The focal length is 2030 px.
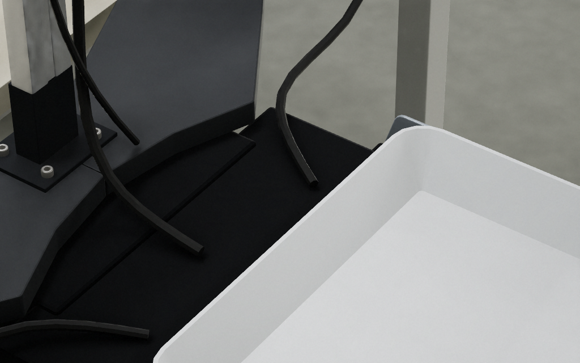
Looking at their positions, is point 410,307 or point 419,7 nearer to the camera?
point 410,307

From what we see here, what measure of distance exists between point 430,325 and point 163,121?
25.6 cm

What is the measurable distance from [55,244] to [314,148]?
0.204 meters

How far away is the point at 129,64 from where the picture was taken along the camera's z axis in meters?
1.462

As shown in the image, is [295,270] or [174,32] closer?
[295,270]

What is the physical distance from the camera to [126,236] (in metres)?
1.344

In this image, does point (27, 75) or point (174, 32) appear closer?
point (27, 75)

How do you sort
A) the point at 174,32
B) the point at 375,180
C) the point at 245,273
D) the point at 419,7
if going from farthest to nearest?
the point at 419,7 → the point at 174,32 → the point at 375,180 → the point at 245,273

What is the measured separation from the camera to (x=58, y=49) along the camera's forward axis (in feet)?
4.385

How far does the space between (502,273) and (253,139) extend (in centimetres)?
21.8

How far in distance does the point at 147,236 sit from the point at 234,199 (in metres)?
0.069

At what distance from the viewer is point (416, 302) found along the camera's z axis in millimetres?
1294

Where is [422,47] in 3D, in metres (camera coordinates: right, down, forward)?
(0.140, -0.142, 2.148)

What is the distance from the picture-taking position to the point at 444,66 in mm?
2195

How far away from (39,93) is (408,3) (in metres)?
0.848

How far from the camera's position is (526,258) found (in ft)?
4.347

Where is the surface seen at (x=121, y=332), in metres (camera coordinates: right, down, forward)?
(-0.105, 0.094, 1.268)

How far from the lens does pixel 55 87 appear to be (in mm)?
1349

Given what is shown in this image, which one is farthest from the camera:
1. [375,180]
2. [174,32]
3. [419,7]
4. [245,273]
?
[419,7]

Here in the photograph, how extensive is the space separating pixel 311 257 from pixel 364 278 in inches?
1.54

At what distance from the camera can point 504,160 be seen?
1.344 metres

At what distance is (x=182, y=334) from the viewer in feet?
3.990

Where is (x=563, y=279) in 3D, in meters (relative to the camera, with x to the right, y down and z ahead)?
(0.176, 0.063, 1.309)
